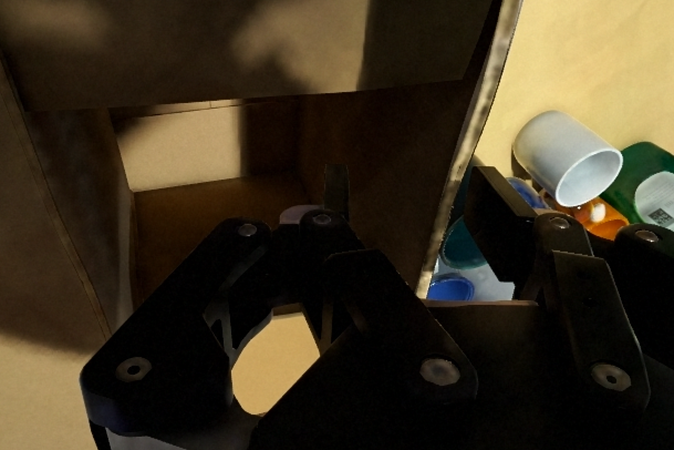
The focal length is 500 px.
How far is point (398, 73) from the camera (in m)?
0.18
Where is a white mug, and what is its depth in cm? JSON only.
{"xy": [558, 155], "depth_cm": 51.9}
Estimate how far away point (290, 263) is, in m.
0.12
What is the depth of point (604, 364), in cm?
7.7
